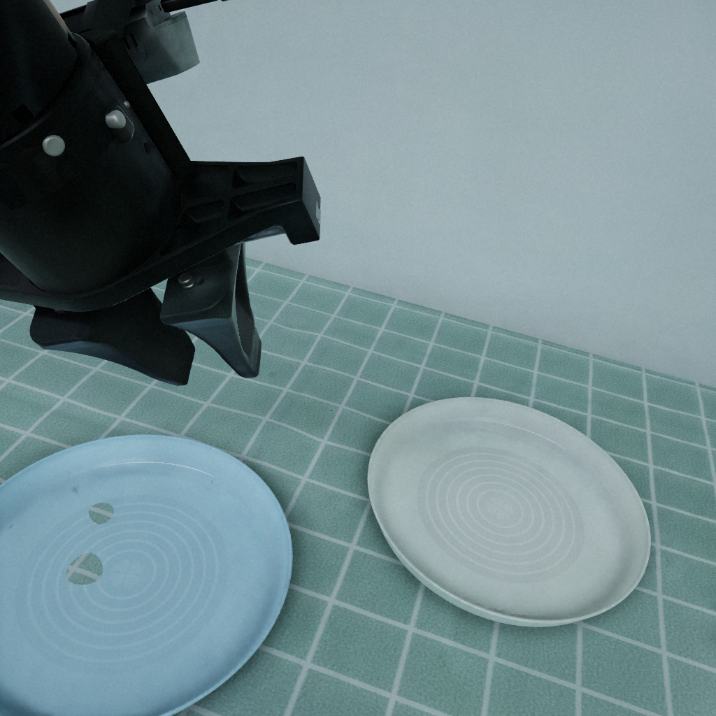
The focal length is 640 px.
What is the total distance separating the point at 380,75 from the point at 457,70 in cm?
6.2

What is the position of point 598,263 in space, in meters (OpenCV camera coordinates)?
(0.205, -0.080, 0.547)

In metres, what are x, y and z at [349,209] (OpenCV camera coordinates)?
(-0.008, -0.137, 0.592)

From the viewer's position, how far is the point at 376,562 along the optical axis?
0.392 meters

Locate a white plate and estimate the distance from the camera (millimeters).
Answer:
(485, 497), 437 millimeters

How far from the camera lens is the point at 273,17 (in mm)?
518

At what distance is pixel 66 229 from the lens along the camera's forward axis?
181 millimetres

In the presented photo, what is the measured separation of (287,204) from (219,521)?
258mm

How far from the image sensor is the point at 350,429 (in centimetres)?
47.9

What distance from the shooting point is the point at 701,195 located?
0.492m

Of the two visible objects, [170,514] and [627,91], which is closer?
[170,514]

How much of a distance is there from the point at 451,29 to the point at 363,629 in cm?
42.2

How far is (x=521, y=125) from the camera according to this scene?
0.505 m

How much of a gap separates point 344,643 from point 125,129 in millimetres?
283

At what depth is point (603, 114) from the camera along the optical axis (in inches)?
18.99

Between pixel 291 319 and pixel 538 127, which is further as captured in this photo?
pixel 291 319

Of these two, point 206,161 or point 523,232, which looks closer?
point 206,161

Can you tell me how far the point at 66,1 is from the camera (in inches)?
22.25
